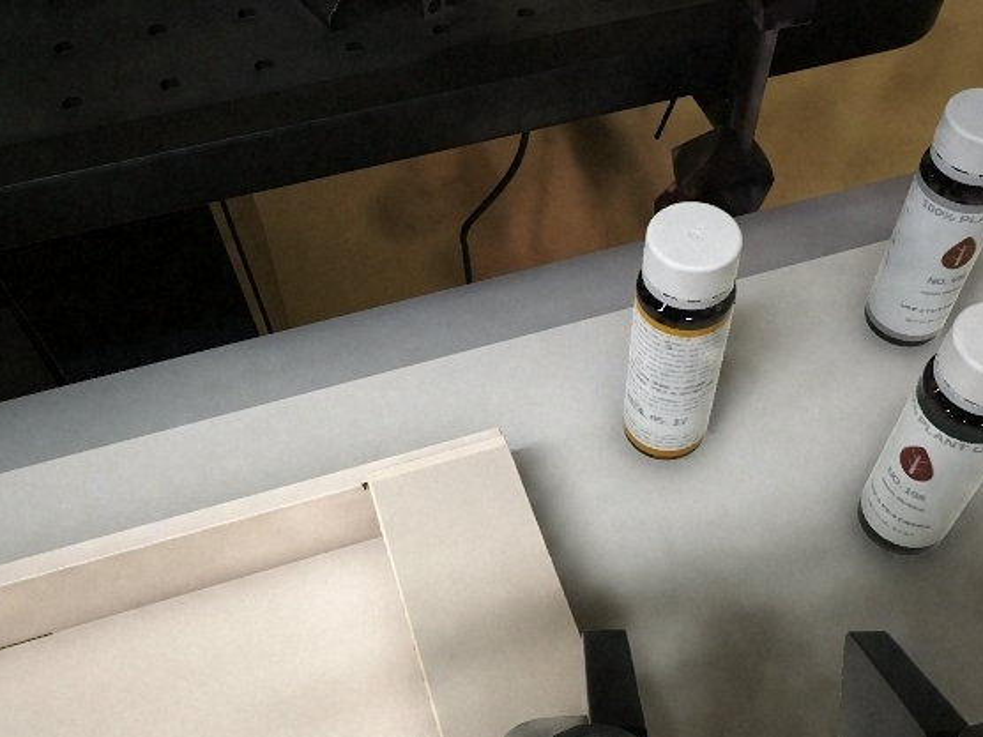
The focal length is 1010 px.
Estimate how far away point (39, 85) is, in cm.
32.1
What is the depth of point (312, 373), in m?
0.304
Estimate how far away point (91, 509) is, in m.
0.275
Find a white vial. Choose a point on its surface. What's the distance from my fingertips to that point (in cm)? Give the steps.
Where the fingertips would meet: pixel (730, 687), depth ≈ 16.8 cm
White vial: pixel (665, 340), depth ≈ 24.0 cm
Forward = object depth - fingertip depth = 24.0 - 16.8 = 7.2 cm
Right of the fingertips ≈ -0.4 cm
Down from the fingertips ≈ -6.4 cm
Total distance = sqrt(forward^2 + right^2 + down^2) = sqrt(7.2^2 + (-0.4)^2 + (-6.4)^2) = 9.6 cm
